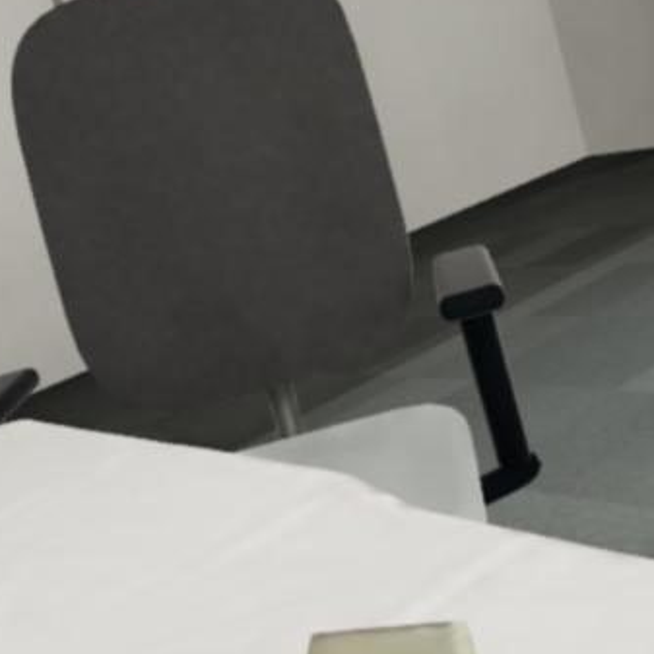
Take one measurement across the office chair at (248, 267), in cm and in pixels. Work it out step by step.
Actual size ≈ 45.7 cm
Opposite edges: (66, 318), (405, 224)
Size in pixels = sqrt((405 - 66)^2 + (318 - 224)^2) = 352 px
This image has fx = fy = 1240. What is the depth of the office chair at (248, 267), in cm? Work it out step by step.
Distance = focal length * actual size / size in pixels = 1240 * 45.7 / 352 = 161.0 cm
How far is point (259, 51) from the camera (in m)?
1.601
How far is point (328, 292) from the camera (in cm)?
159.3
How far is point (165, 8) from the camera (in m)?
1.606
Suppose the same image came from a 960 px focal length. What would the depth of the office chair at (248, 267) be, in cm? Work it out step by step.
Distance = focal length * actual size / size in pixels = 960 * 45.7 / 352 = 124.6 cm
